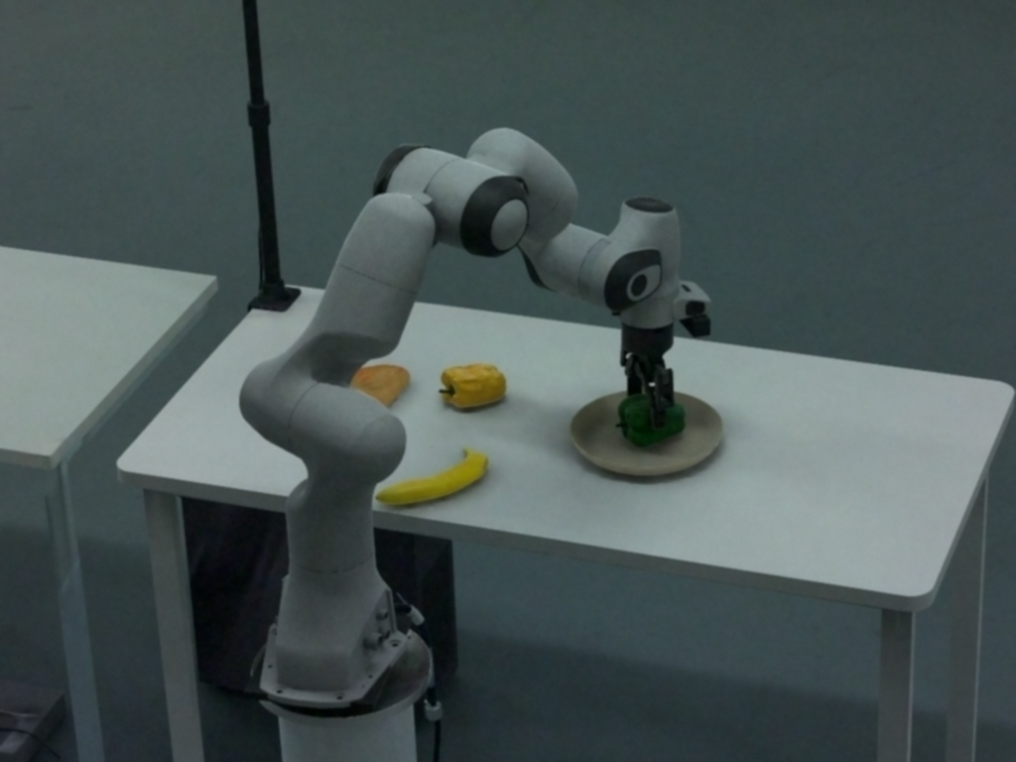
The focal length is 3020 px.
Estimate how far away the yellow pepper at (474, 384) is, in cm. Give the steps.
Actual span: about 9.9 cm
Edges: (439, 389), (505, 380)
Apparent span = sqrt((505 - 439)^2 + (389 - 380)^2) = 67 px
Depth = focal length * actual span / apparent span = 3020 * 9.9 / 67 = 446.2 cm
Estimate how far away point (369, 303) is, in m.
3.74
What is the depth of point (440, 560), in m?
5.09
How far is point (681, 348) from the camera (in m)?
4.61
